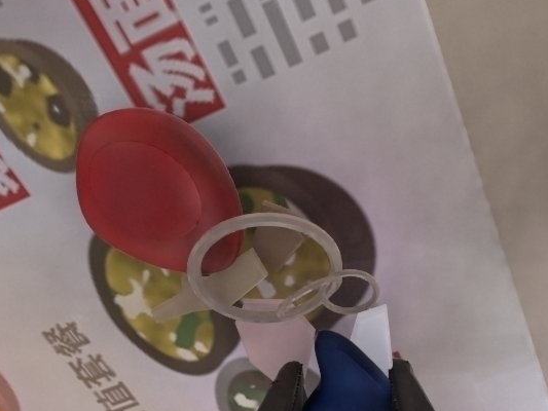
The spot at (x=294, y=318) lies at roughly ninety millimetres from the camera.
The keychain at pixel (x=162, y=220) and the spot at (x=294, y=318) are thirty-six millimetres apart.
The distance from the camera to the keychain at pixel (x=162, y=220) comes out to eighty-four millimetres.
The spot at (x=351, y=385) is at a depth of seventy-eight millimetres.
